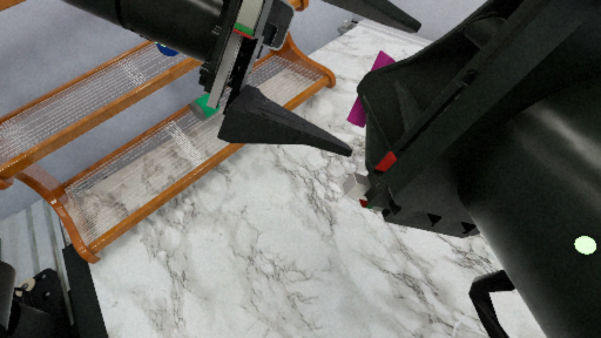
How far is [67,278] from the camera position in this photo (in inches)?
17.61

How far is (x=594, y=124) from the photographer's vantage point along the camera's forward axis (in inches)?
2.72

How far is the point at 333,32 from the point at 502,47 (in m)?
0.757

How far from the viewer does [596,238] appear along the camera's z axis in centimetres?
6.1

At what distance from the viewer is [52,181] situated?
1.639 feet

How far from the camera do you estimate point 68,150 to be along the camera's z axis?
567mm

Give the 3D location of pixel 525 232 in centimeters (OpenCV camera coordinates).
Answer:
(5.3, 1.5, 7.4)

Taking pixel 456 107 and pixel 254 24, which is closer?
pixel 456 107

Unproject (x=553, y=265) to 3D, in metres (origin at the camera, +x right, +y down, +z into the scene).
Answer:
(0.054, 0.021, 0.068)

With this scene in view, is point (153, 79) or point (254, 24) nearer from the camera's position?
point (254, 24)

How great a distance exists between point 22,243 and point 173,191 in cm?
27.7

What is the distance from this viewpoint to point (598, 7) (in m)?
0.063

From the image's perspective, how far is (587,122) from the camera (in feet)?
0.230

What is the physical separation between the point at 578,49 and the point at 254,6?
0.426 ft

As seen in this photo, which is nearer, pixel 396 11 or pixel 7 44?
pixel 396 11

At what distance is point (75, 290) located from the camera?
42.6cm

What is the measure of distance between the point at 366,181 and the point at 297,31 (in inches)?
27.03

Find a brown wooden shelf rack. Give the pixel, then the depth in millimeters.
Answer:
[93,196], 501 millimeters
